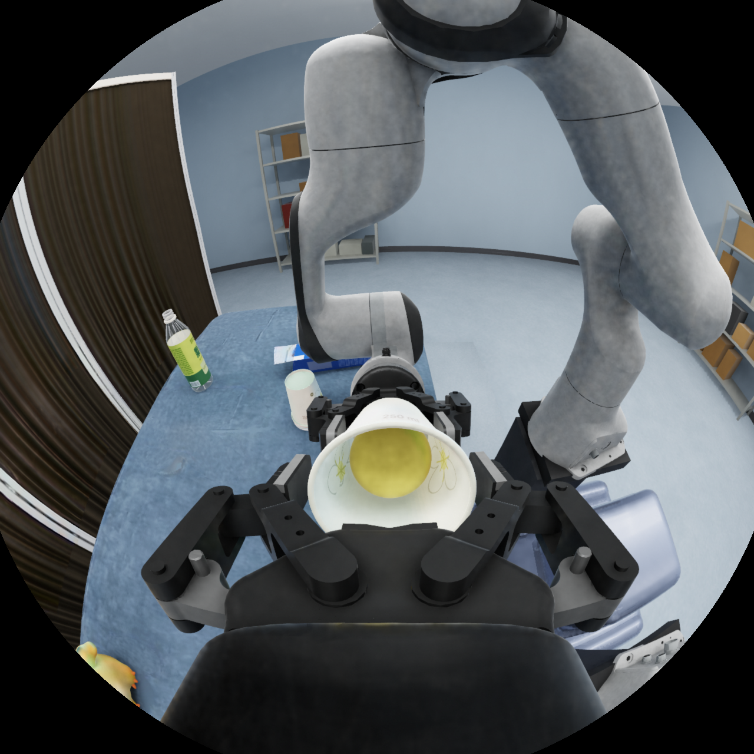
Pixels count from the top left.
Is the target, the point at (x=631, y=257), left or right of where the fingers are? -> right
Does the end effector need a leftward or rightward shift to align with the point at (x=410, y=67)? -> right
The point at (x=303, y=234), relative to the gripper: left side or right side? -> left
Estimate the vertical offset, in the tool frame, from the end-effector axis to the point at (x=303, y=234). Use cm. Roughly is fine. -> up: 18
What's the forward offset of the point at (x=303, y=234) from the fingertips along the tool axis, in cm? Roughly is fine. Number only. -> 12
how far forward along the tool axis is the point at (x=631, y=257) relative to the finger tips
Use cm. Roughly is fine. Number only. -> 7
